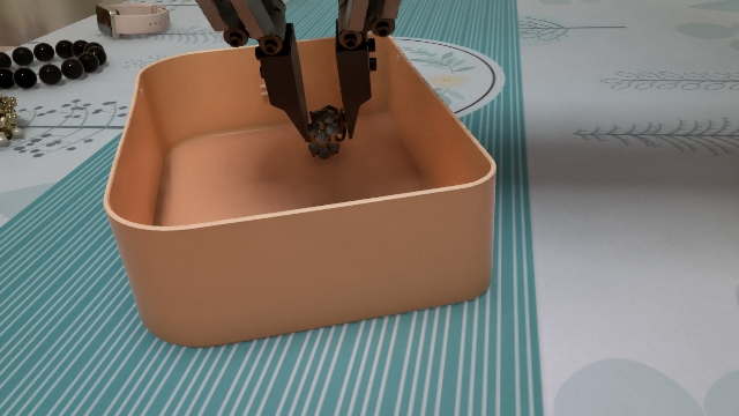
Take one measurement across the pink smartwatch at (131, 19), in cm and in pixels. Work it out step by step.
Real size: about 6.5 cm
Edge pixels: (97, 21), (169, 18)
Size in pixels = sqrt((169 - 97)^2 + (21 - 18)^2) = 72 px
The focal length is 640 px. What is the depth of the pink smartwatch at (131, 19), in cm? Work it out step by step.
Distance from the camera = focal length * real size / size in pixels = 640 * 6.5 / 72 = 57.8 cm
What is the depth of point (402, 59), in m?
0.32
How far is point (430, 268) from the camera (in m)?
0.21
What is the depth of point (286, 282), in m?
0.20
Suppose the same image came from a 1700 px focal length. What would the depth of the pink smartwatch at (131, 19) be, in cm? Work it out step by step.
Distance from the camera = focal length * real size / size in pixels = 1700 * 6.5 / 72 = 153.5 cm
